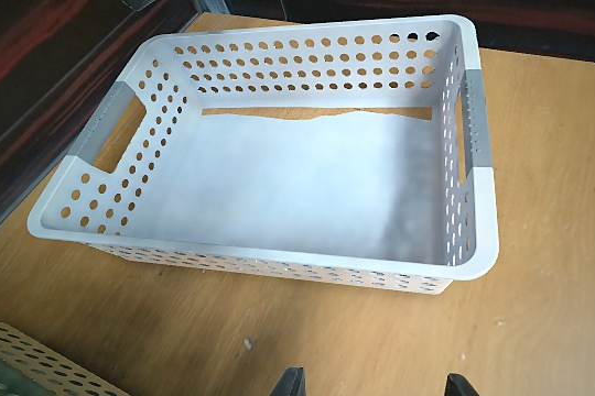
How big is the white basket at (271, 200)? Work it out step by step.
True size ≈ 29.8 cm
Opposite edges: (49, 180), (491, 151)
Apparent size = √((491 − 49)² + (180 − 151)²) = 443 px
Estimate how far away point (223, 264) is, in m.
0.227
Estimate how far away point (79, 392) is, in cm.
18.6
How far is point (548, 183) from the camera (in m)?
0.250
